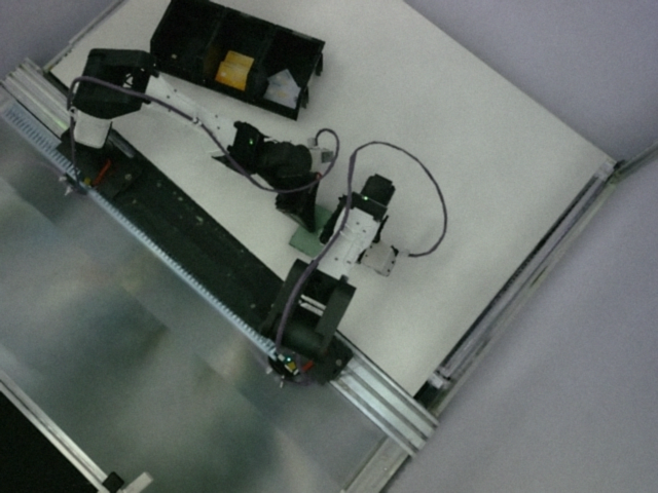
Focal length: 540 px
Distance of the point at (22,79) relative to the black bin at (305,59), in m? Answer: 0.66
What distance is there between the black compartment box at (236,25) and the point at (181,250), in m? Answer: 0.54
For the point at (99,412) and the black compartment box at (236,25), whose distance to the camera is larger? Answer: black compartment box at (236,25)
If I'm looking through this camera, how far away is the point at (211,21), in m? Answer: 1.27
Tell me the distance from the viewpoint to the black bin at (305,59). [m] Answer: 1.27
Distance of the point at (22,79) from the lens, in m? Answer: 1.25
